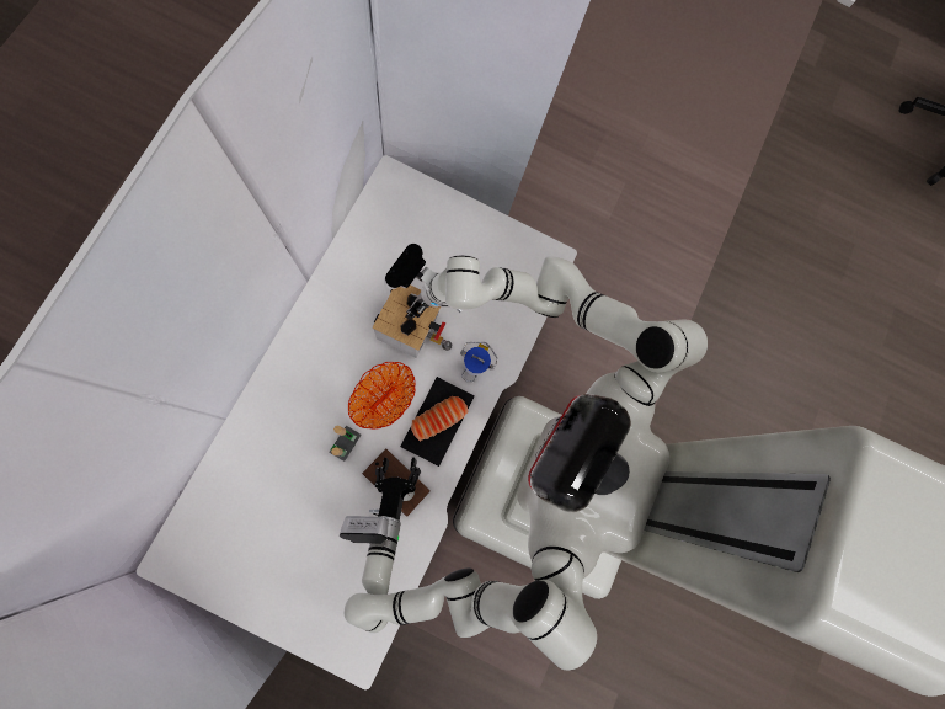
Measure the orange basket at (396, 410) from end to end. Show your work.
Actual size ~ 17.7 cm
Endpoints: (366, 428), (399, 362)
Apparent size = sqrt((399 - 366)**2 + (428 - 362)**2) = 74 px
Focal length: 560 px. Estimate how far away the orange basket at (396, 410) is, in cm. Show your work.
Distance from the camera = focal length * actual size / apparent size = 560 * 17.7 / 74 = 133.9 cm
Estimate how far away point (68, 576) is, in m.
1.037
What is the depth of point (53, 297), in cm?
67.1
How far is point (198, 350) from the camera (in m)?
1.064
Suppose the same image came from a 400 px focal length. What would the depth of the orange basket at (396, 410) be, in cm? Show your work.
Distance from the camera = focal length * actual size / apparent size = 400 * 17.7 / 74 = 95.7 cm
